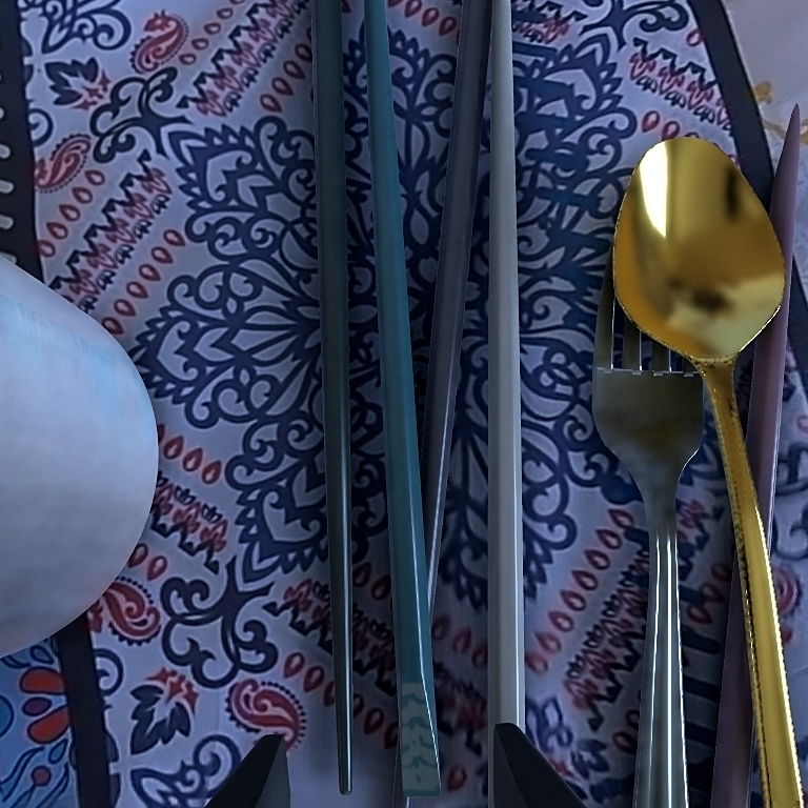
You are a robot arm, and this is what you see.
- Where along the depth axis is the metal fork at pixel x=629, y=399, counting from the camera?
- 15.6 cm.
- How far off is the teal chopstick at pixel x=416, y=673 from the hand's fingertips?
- 3.8 cm.
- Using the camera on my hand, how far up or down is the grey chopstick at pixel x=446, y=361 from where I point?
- 4.3 cm up.
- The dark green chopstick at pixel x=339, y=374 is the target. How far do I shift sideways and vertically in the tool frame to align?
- 1.0 cm to the left, then 4.0 cm up.
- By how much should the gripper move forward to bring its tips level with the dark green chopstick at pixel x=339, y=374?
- 6.8 cm.
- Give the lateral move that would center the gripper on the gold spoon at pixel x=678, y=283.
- 6.5 cm to the right.
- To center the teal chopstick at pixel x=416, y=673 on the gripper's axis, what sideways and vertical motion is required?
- 0.5 cm to the right, then 1.3 cm down.
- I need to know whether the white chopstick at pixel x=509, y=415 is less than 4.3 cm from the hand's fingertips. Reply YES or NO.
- NO.
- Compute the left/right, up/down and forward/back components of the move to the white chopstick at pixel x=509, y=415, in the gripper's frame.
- 2.7 cm to the right, then 3.3 cm up, then 6.0 cm forward.
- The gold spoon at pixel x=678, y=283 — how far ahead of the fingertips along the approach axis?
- 7.2 cm.
